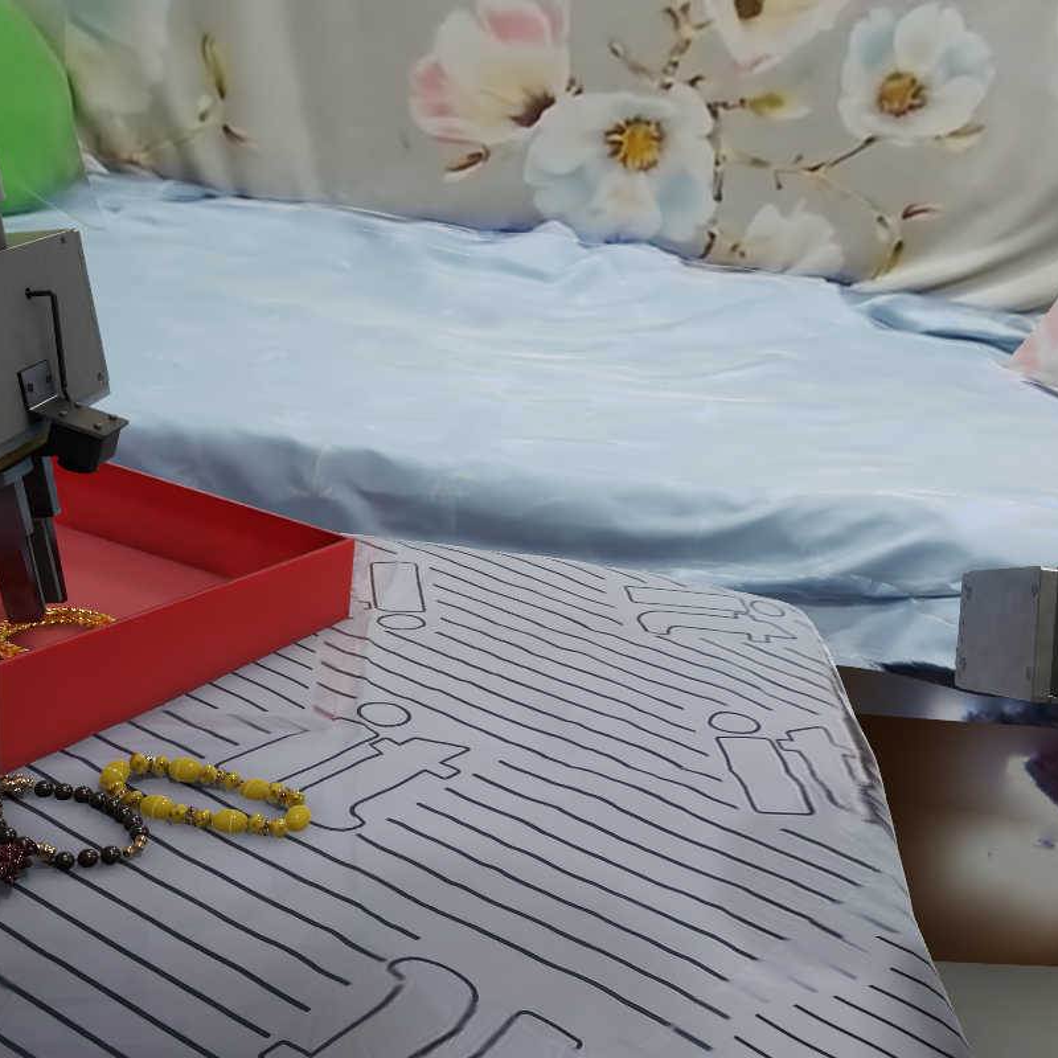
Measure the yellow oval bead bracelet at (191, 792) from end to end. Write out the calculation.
Real size: about 9.1 cm
Edges: (100, 775), (310, 815)
Size in pixels = sqrt((310 - 100)^2 + (815 - 775)^2) = 214 px
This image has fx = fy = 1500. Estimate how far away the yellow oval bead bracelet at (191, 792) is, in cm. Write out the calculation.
Distance = focal length * real size / size in pixels = 1500 * 9.1 / 214 = 63.8 cm
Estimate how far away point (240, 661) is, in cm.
76.7
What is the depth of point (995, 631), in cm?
51.8
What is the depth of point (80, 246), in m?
0.727
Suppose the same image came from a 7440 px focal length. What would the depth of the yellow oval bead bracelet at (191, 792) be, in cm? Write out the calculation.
Distance = focal length * real size / size in pixels = 7440 * 9.1 / 214 = 316.4 cm
